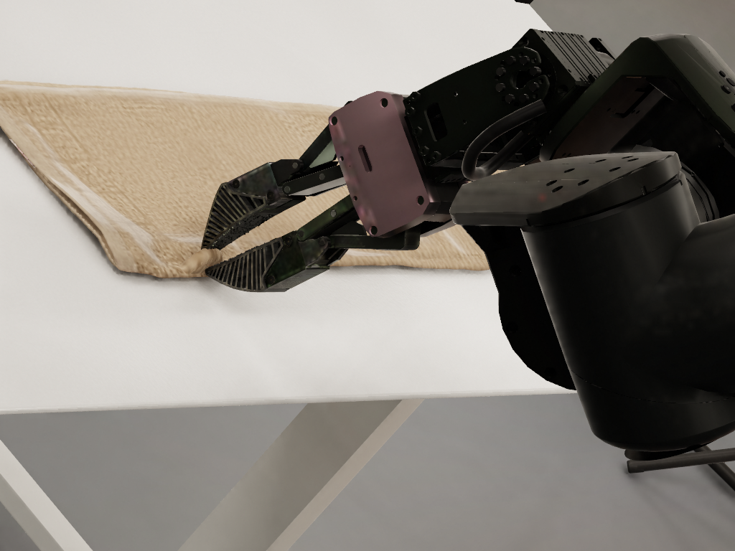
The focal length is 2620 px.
What's the distance to the point at (535, 146) from the camera position? Answer in metres.
Answer:
1.51 m
Which of the two, the point at (629, 320) or the point at (275, 14), is further from the camera?
Answer:
The point at (275, 14)
Is the point at (253, 309) or is the point at (487, 303) the farther one from the camera?
Answer:
The point at (487, 303)
What is the distance between the camera and the point at (648, 326)? Answer in metres.
Answer:
1.14 m
What's the distance to the point at (148, 439) from the camera position? Answer in metres.
Answer:
3.07 m
What distance is there between the point at (487, 303) and the point at (275, 14)? Answer in metres.
Answer:
0.31 m
How much distance lies between the point at (253, 309) and the point at (535, 146), point to point? Answer in metres.
Answer:
0.21 m
